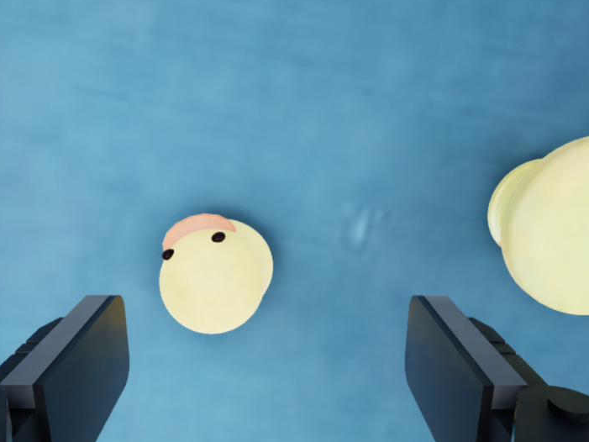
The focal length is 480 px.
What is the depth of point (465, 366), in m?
0.076
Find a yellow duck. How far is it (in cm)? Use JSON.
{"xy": [196, 292], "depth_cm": 12.5}
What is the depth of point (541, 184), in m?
0.121
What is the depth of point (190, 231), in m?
0.137
